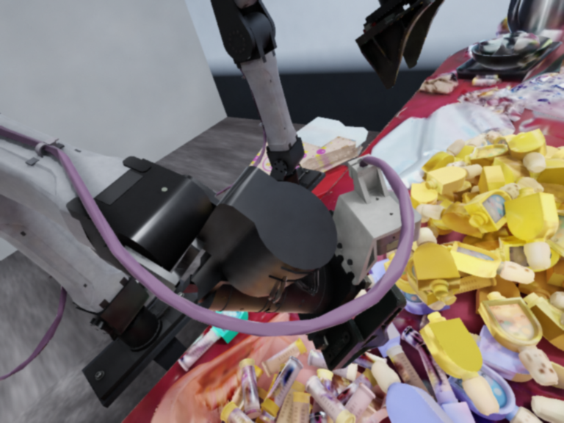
viewer distance to the spot at pixel [62, 217] (inches): 8.0
the spot at pixel [150, 338] depth from viewpoint (inches): 19.7
measured distance the black container at pixel [526, 55] to the small tube at pixel [296, 347] (inches): 45.6
